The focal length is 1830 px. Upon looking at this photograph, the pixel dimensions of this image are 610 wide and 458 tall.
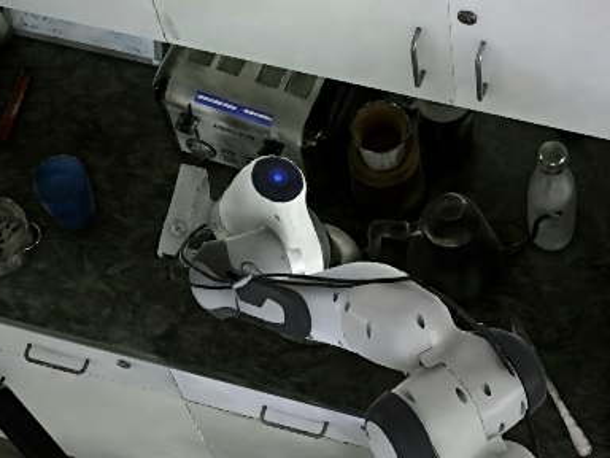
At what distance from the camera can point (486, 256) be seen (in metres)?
2.683

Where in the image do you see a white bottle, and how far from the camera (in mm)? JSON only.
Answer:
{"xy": [558, 188], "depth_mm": 2599}

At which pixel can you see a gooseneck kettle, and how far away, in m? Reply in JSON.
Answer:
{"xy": [466, 288], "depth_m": 2.704}

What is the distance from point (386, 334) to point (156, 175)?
932 millimetres

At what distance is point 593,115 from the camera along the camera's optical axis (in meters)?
2.286

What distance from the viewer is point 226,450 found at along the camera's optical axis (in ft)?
10.335

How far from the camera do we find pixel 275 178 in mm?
2326

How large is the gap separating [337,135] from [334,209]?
13.8cm

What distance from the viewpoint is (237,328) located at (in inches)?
109.24

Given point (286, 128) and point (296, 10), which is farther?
point (286, 128)

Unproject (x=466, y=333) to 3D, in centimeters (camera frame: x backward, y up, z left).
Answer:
(-208.5, -11.9, -18.4)

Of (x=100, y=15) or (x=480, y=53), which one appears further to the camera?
(x=100, y=15)

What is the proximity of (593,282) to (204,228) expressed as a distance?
0.636 metres

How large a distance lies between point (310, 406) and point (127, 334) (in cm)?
29.9

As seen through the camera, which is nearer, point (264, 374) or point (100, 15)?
point (100, 15)

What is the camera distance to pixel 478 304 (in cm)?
274.7

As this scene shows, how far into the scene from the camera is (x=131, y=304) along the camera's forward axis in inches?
110.71

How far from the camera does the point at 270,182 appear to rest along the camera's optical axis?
2.321 meters

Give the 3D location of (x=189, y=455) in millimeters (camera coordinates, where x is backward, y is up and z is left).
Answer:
(-3256, -403, 205)
